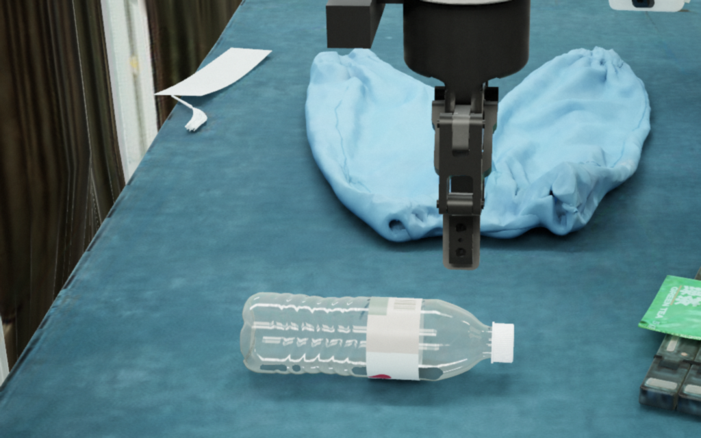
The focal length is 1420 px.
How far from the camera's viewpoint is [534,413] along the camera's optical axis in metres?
1.088

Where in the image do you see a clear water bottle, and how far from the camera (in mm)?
(291, 348), 1113 mm

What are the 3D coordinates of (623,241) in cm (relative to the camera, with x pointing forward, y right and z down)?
(136.0, 26.1, 2.1)

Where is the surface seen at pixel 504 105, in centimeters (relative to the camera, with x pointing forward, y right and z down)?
(159.6, 17.3, -12.8)

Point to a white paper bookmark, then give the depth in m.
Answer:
(207, 79), 1.818 m

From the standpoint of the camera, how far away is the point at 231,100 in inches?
68.86

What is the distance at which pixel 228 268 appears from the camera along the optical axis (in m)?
1.326

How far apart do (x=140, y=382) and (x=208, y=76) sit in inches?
29.69

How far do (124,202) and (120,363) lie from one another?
13.10 inches

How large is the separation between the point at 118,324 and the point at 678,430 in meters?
0.482

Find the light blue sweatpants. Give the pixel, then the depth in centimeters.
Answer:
[580,124], 156.6 centimeters

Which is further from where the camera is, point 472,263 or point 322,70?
point 322,70

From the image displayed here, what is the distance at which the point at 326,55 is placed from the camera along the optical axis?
5.759 feet

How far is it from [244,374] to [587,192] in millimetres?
406

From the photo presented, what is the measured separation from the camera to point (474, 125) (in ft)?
2.622

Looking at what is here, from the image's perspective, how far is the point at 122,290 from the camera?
4.234 ft

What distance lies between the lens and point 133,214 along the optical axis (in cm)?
144.3

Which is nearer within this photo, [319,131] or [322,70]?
[319,131]

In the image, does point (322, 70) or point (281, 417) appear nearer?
point (281, 417)

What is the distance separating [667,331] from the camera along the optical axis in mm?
1154
